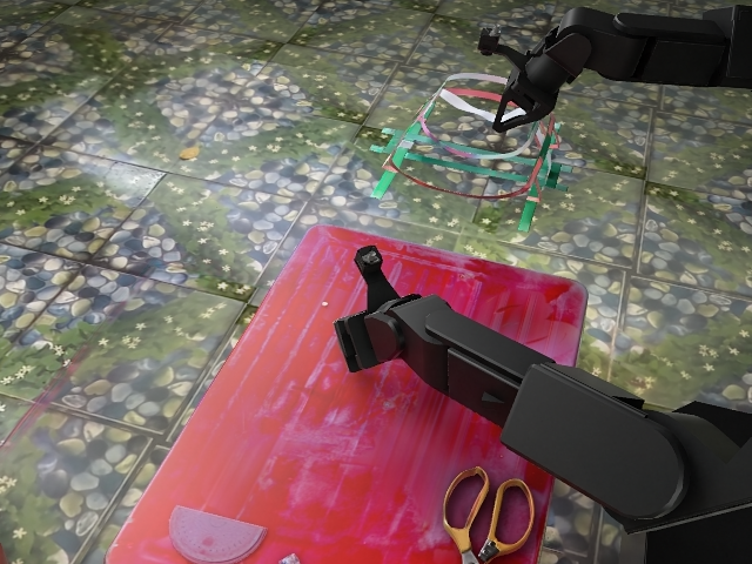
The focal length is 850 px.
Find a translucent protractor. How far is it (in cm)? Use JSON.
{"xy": [215, 546], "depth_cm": 88.9}
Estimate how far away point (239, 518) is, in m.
0.918
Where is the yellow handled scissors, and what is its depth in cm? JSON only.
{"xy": [490, 552], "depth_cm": 88.5}
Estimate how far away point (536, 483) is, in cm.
96.3
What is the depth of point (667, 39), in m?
1.097
